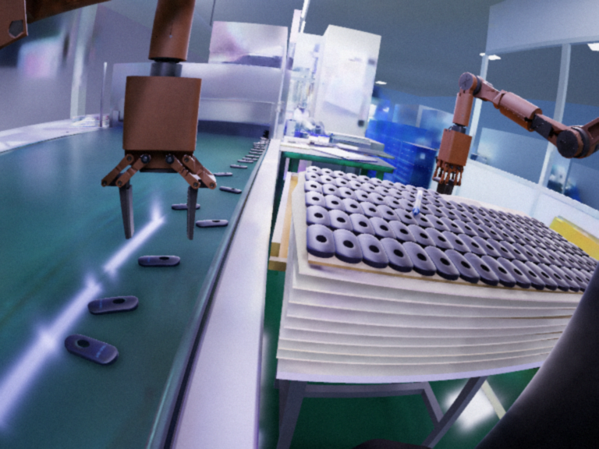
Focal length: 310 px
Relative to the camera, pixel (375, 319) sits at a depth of 0.232 m.
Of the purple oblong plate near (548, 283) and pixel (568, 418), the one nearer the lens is pixel (568, 418).
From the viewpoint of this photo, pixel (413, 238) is 0.295 m away.
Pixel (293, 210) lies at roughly 0.334 m from the camera.
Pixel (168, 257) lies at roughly 0.378 m from the camera.
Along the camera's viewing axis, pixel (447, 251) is 0.280 m out.
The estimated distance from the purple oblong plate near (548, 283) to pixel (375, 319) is 0.197 m.
